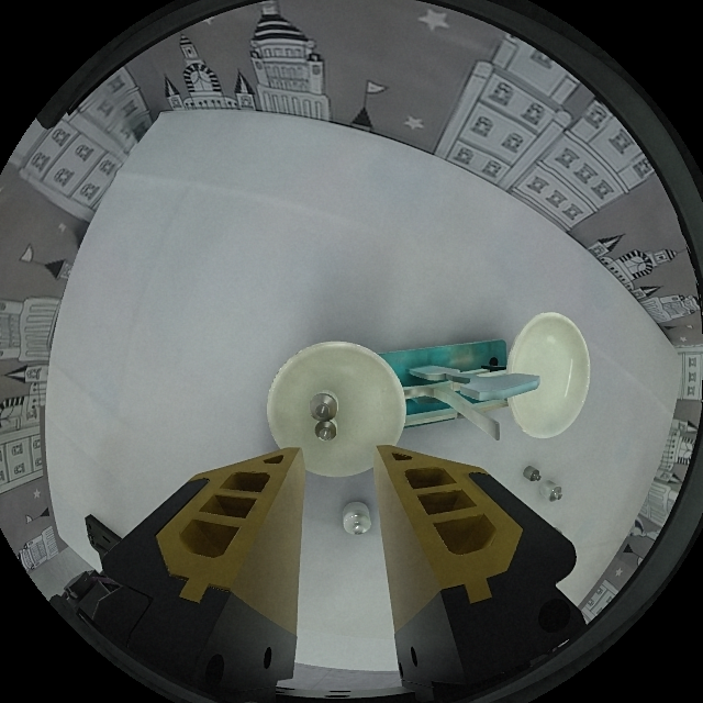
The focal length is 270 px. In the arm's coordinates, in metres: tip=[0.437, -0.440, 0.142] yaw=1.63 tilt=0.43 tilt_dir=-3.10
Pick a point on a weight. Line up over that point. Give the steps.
Weight: pixel (322, 409)
Where the gripper would land: (339, 421)
Offset right in the image ≈ -0.007 m
Offset up in the image ≈ 0.011 m
Image right, in the arm's axes = (cos(yaw), sin(yaw)) = (cos(1.63), sin(1.63)) = (-0.059, 0.998)
Image up, in the arm's axes = (-sin(yaw), cos(yaw)) = (-0.998, -0.059)
Move = offset right × image right + offset up × image up = -0.007 × (-0.059, 0.998) + 0.011 × (-0.998, -0.059) = (-0.011, -0.008) m
Target = tip + move = (0.437, -0.440) + (-0.011, -0.008) = (0.426, -0.448) m
Length of the move = √((-0.011)² + (-0.008)²) = 0.014 m
Lined up to begin with (within 0.02 m)? 0.014 < 0.02, so yes
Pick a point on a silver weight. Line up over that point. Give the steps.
Silver weight: pixel (354, 523)
Where the gripper would land: (339, 421)
Offset right in the image ≈ 0.008 m
Offset up in the image ≈ -0.104 m
Image right, in the arm's axes = (cos(yaw), sin(yaw)) = (cos(1.63), sin(1.63)) = (-0.059, 0.998)
Image up, in the arm's axes = (-sin(yaw), cos(yaw)) = (-0.998, -0.059)
Move = offset right × image right + offset up × image up = 0.008 × (-0.059, 0.998) + (-0.104) × (-0.998, -0.059) = (0.103, 0.014) m
Target = tip + move = (0.437, -0.440) + (0.103, 0.014) = (0.540, -0.426) m
Length of the move = √(0.103² + 0.014²) = 0.104 m
Lined up to begin with (within 0.02 m)? 0.104 ≥ 0.02, so no
